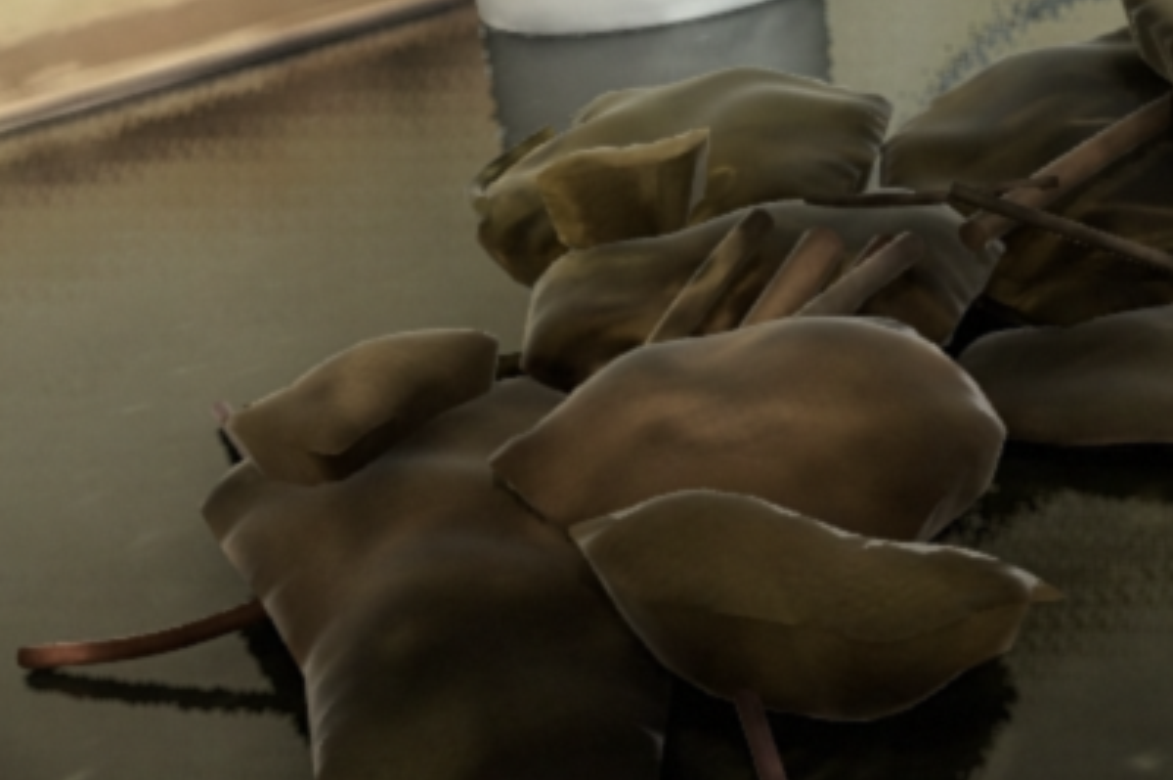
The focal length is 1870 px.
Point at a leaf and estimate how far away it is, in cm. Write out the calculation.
Position in the image: (778, 614)
Edges: (589, 561), (988, 659)
Size in the image = √((988 − 589)² + (659 − 561)²) = 411 px
True size ≈ 3.3 cm
Depth = focal length × true size ÷ size in the image = 1870 × 3.3 ÷ 411 = 15.0 cm
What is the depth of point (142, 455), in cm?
23.5
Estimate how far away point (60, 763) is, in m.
0.17
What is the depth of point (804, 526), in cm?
15.1
